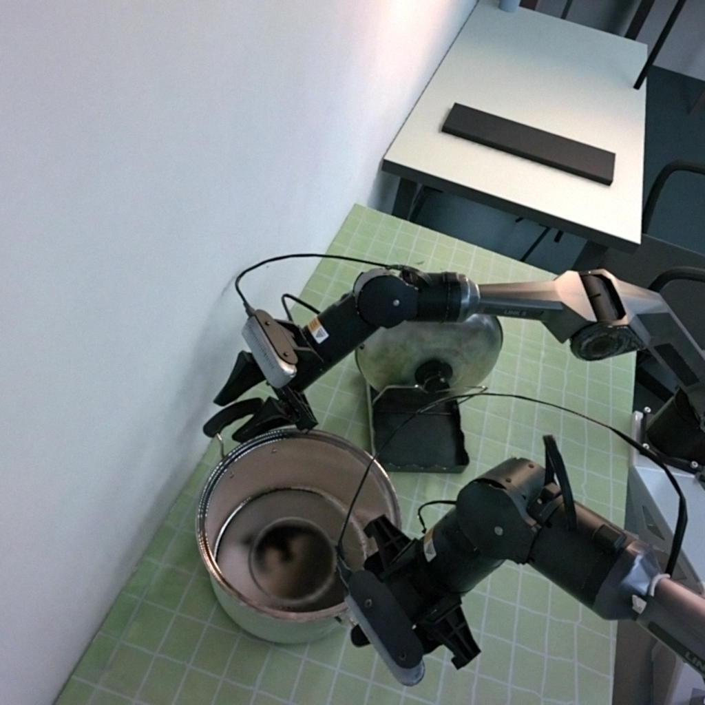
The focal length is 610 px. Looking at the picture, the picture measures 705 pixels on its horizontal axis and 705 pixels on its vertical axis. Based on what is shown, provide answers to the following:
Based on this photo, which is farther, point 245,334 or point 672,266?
point 672,266

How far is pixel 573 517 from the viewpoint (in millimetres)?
398

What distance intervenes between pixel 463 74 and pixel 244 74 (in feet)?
4.489

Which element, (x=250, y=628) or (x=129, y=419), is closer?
(x=129, y=419)

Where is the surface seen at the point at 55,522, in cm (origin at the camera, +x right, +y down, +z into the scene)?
(-24.6, 14.0, 50.3)

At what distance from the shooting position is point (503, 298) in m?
0.676

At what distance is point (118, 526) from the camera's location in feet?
2.104

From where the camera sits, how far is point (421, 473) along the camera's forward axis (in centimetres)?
87.6

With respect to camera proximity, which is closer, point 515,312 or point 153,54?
point 153,54

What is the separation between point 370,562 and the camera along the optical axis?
566mm

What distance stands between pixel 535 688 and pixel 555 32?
6.692ft

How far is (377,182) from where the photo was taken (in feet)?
4.852

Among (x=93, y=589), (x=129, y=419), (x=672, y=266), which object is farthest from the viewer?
(x=672, y=266)

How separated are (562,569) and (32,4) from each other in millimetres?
439

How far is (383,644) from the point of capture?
0.463 metres

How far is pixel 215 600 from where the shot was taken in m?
0.722

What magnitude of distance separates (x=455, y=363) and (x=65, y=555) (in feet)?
1.718

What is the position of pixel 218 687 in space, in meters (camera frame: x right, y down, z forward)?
(-0.146, 0.366, 0.665)

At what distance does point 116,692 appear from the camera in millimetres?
647

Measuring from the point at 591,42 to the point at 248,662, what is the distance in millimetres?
2147

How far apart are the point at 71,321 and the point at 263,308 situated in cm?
46.3

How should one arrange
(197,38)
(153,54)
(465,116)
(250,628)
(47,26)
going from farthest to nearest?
(465,116) → (250,628) → (197,38) → (153,54) → (47,26)

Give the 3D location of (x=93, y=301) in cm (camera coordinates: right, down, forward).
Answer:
(-18.7, -3.7, 44.1)
